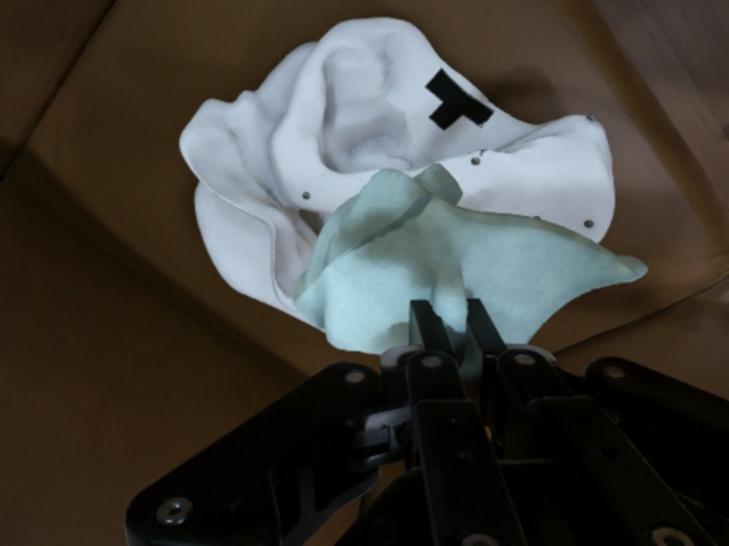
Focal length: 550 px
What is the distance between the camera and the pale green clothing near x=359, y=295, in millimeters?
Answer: approx. 189 millimeters
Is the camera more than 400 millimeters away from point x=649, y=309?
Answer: yes
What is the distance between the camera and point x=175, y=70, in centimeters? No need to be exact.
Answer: approx. 48 centimeters
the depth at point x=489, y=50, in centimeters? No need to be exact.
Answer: approx. 43 centimeters
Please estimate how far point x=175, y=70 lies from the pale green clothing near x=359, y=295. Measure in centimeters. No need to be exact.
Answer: approx. 38 centimeters
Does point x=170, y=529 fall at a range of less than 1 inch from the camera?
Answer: no
